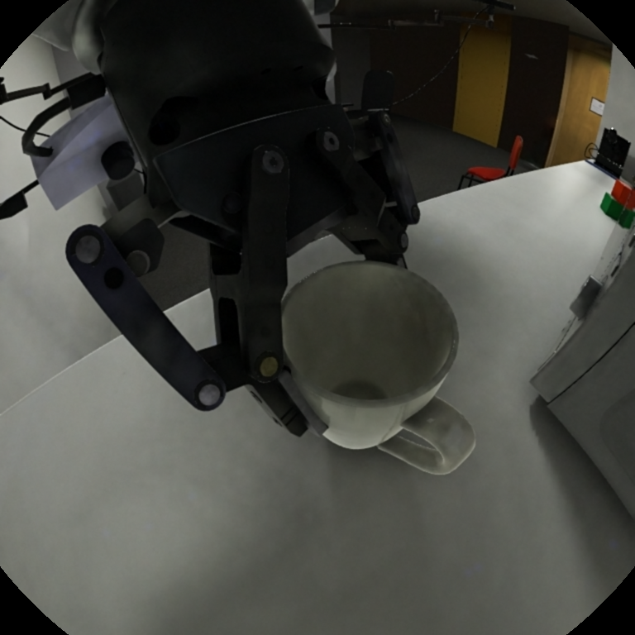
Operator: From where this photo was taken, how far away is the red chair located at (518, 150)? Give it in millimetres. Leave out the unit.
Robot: 1218
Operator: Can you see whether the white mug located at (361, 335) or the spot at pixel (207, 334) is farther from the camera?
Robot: spot at pixel (207, 334)
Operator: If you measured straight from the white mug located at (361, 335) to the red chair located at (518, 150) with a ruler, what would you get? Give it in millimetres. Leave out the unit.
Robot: 1963
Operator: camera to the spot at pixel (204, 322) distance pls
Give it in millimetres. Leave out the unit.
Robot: 251
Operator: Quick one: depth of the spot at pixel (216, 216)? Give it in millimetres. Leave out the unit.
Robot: 65
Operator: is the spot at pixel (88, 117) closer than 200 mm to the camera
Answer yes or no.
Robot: Yes
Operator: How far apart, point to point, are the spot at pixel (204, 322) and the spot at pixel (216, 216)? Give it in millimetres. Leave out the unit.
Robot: 206
